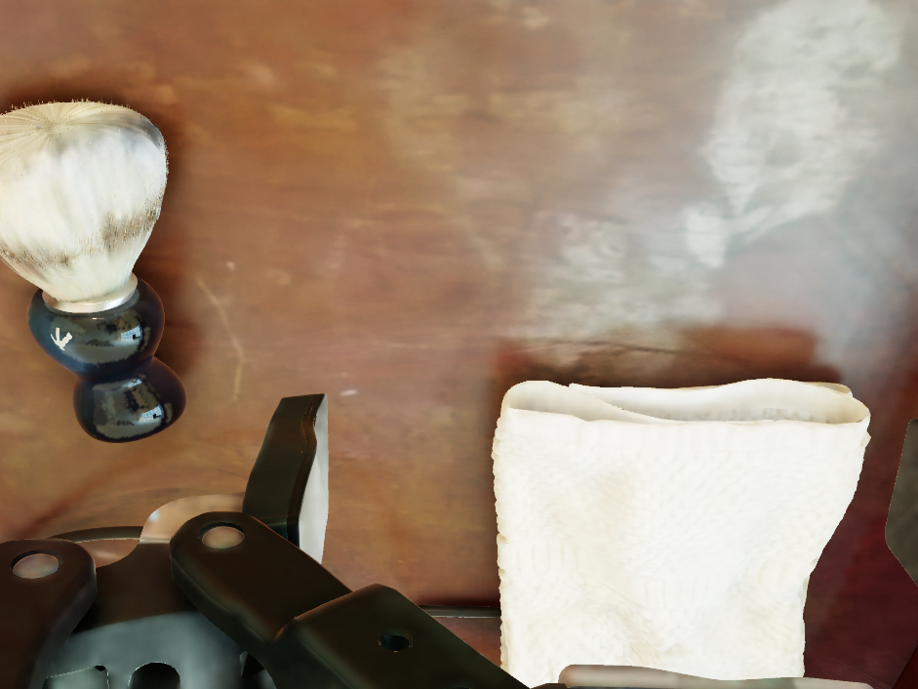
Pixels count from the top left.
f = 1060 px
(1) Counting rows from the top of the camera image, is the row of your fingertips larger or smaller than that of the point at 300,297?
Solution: larger
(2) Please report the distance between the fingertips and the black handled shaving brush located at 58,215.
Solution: ~17 centimetres
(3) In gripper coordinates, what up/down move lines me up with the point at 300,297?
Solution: down by 4 centimetres
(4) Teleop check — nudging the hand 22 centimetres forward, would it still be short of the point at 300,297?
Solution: no
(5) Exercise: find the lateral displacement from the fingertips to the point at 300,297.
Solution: left by 7 centimetres
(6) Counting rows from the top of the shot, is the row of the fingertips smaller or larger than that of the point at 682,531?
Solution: smaller
